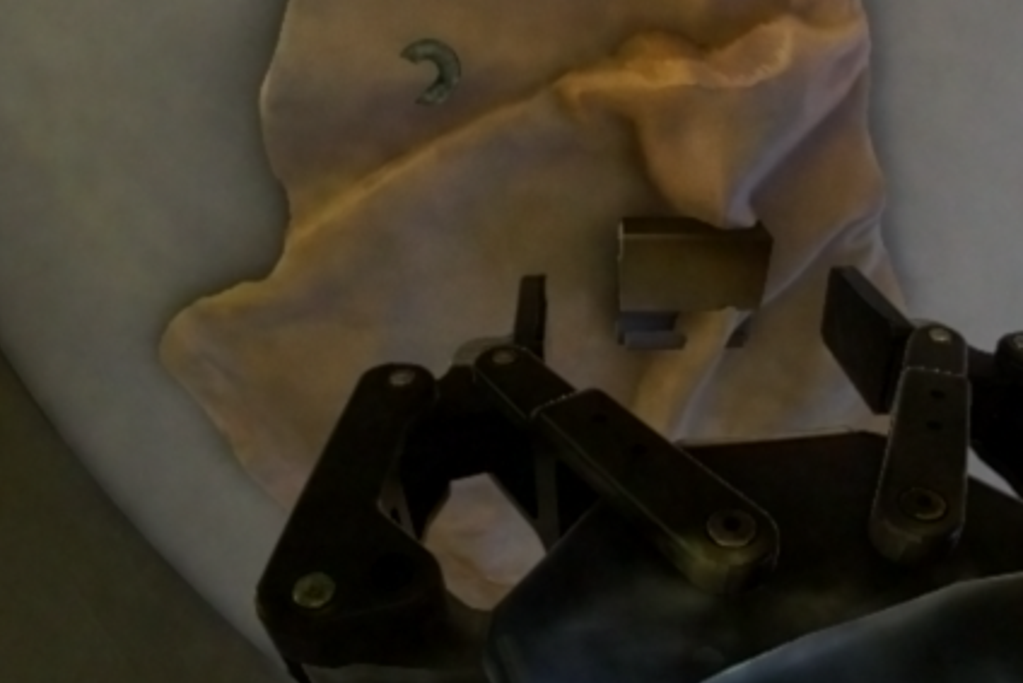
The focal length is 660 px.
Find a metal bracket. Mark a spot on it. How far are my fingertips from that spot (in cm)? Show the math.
Where the fingertips would meet: pixel (687, 291), depth ≈ 16.9 cm
Metal bracket: pixel (674, 264), depth ≈ 18.3 cm
Ahead = object depth - fingertip depth = 18.3 - 16.9 = 1.4 cm
Right of the fingertips ≈ -0.2 cm
Down from the fingertips ≈ -0.7 cm
Distance = sqrt(ahead^2 + right^2 + down^2) = sqrt(1.4^2 + (-0.2)^2 + (-0.7)^2) = 1.6 cm
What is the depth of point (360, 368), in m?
0.208
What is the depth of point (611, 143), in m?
0.185
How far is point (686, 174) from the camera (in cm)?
18.0
